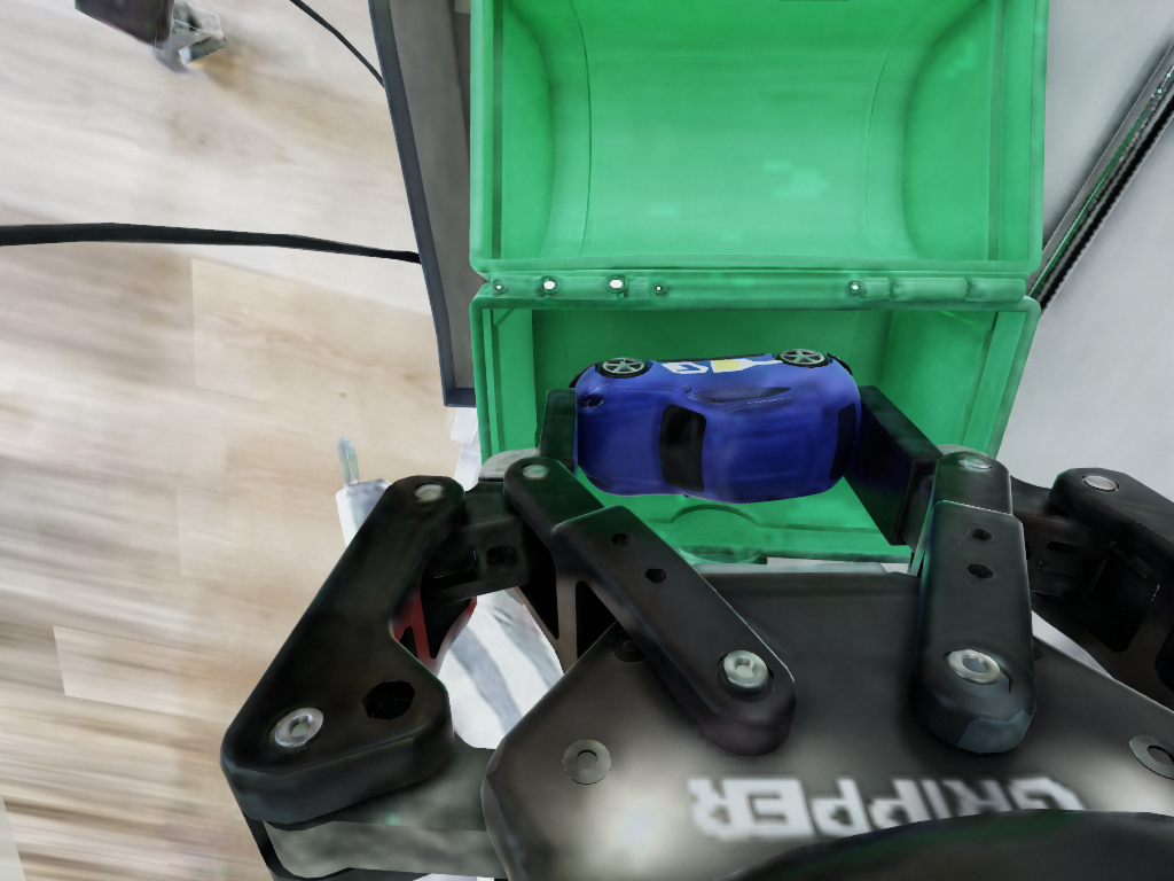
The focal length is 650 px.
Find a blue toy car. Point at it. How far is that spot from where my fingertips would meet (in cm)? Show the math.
Where the fingertips would meet: at (704, 411), depth ≈ 16.9 cm
Blue toy car: at (759, 404), depth ≈ 14.0 cm
Forward = object depth - fingertip depth = 14.0 - 16.9 = -2.9 cm
Right of the fingertips ≈ 0.7 cm
Down from the fingertips ≈ 0.0 cm
Straight-line distance = sqrt(forward^2 + right^2 + down^2) = sqrt((-2.9)^2 + 0.7^2 + 0.0^2) = 3.0 cm
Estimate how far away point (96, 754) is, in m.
1.300
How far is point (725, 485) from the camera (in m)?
0.148
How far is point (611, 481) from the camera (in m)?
0.158
